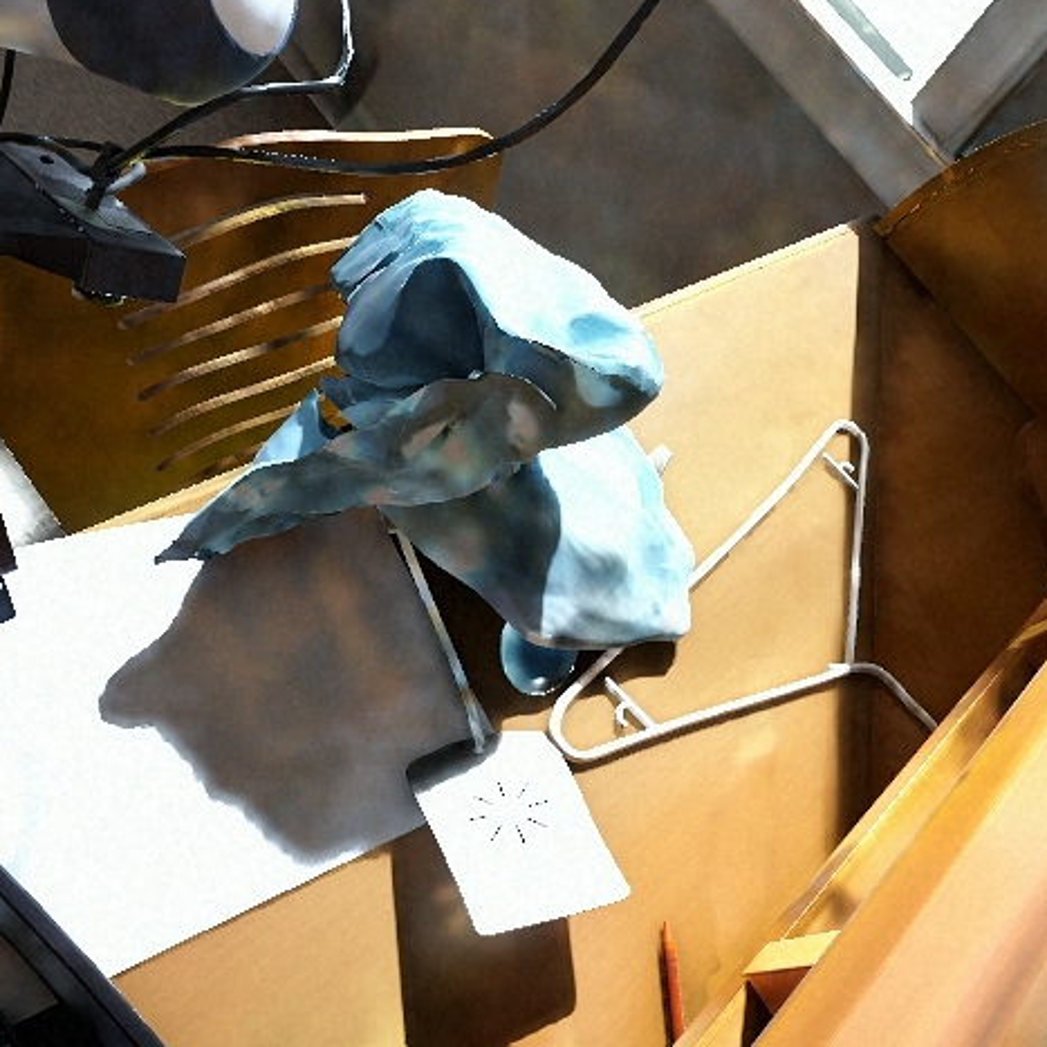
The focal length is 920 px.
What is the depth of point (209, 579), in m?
0.518
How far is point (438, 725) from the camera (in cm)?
53.8
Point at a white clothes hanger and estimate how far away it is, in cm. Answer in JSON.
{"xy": [601, 664], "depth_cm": 59.9}
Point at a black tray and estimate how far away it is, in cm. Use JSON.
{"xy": [12, 906], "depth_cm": 37.6}
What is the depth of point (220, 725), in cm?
48.5
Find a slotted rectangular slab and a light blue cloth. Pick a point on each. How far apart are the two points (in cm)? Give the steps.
Slotted rectangular slab: at (514, 891), depth ≈ 46.7 cm
Light blue cloth: at (485, 319), depth ≈ 48.7 cm
Gap in the image plane ≈ 29.5 cm
Depth gap = 48.7 - 46.7 = 2.0 cm
Straight-line distance = √(gap in the image plane² + depth gap²) = √(29.5² + 2.0²) = 29.6 cm
